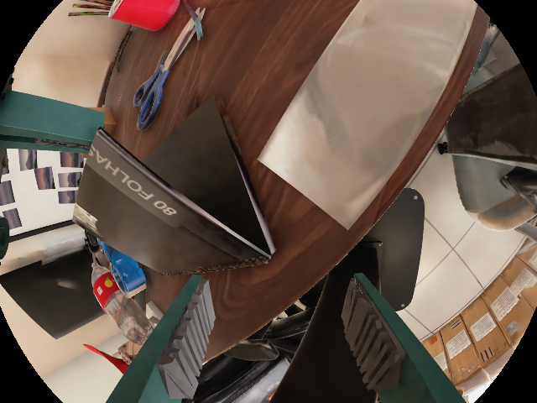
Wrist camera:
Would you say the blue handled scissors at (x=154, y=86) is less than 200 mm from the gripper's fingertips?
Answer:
no
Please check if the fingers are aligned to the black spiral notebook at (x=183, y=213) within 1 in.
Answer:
no
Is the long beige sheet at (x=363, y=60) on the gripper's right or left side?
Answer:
Right for the long beige sheet at (x=363, y=60).
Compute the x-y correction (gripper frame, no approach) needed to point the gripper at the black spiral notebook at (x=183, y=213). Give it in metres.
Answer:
Move the gripper 0.060 m left and 0.024 m up.
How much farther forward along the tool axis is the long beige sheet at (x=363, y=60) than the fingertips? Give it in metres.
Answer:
It's 0.073 m.
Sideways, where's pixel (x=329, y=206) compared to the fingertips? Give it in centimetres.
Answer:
Best guess: 4.5 cm right.
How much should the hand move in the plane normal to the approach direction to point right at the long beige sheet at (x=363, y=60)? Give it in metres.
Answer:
The in-plane displacement from the gripper axis to the long beige sheet at (x=363, y=60) amounts to 0.071 m right and 0.142 m up.
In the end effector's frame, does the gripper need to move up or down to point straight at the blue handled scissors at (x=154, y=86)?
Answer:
To aim directly at the blue handled scissors at (x=154, y=86), the end effector must shift, in its own frame, up.
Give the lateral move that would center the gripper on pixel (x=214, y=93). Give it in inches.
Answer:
My estimate is 2.4 in left.
